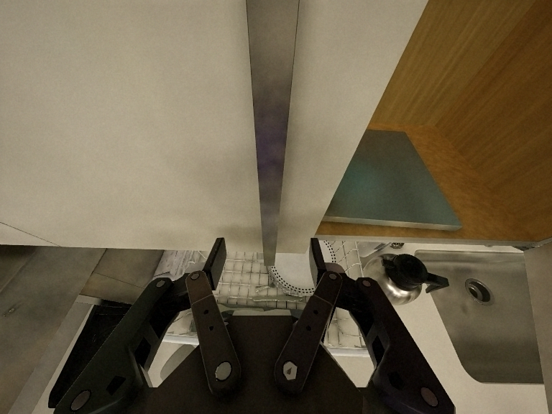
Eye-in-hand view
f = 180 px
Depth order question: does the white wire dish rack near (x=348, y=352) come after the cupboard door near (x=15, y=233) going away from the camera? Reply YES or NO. YES.
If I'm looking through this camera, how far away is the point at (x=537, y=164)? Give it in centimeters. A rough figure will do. I'd estimate 25 centimeters.
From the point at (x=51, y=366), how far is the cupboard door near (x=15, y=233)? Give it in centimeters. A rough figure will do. approx 61 centimeters
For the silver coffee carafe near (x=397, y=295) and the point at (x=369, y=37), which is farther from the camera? The silver coffee carafe near (x=397, y=295) lies farther out.
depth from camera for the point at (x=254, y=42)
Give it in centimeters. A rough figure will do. The point at (x=254, y=42) sits about 4 centimeters away.
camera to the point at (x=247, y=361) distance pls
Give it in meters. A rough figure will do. I'd say 0.07 meters.
